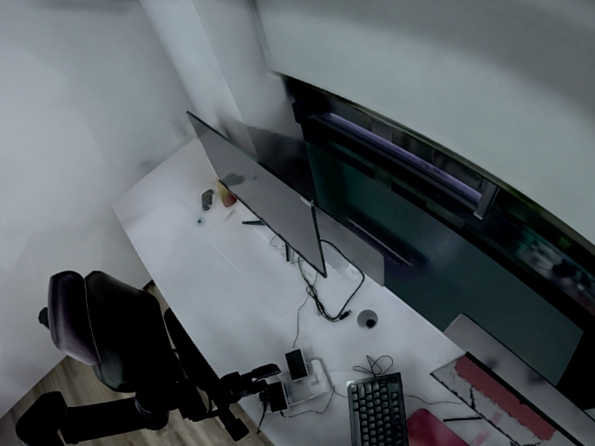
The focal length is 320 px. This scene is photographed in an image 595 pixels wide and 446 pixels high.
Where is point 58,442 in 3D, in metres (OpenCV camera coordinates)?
(-0.436, 0.412, 0.372)

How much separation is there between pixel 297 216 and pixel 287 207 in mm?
37

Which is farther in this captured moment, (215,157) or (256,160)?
(215,157)

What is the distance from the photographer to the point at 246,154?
0.811m

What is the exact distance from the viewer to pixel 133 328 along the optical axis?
41.64 inches

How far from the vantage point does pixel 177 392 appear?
1.814ft

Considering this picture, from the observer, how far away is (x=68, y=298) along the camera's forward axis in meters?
0.809

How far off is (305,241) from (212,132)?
1.399ft

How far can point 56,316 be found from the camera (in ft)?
2.377

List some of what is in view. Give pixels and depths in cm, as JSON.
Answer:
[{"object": "black keyboard", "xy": [387, 401], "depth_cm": 69.4}, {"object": "black power adapter", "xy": [293, 364], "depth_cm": 87.9}, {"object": "black monitor", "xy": [512, 409], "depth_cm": 44.4}]

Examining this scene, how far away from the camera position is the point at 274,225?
1045 mm

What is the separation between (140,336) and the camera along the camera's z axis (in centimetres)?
105.8

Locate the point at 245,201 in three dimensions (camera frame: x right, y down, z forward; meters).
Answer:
(-0.193, -0.078, 1.162)

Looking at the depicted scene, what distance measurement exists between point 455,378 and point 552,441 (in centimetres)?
27.3

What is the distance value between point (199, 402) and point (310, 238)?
1.617ft

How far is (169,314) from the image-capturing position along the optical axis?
141.8 cm

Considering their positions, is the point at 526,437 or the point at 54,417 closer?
the point at 54,417

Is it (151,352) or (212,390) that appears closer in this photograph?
(212,390)
